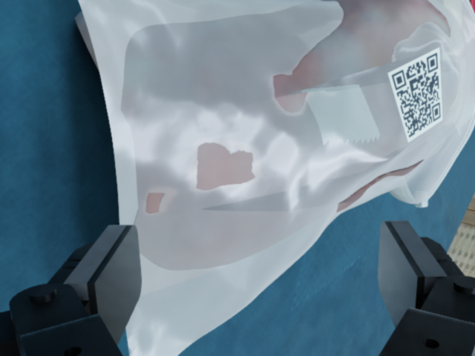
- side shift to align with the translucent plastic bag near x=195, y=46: 2.8 cm left
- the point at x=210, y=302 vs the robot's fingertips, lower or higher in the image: lower
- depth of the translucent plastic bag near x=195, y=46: 23.2 cm
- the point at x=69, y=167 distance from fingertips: 12.8 cm
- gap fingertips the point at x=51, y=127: 12.9 cm
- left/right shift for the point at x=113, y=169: 7.2 cm left
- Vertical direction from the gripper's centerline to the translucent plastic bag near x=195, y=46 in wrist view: up
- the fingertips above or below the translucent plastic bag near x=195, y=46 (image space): below
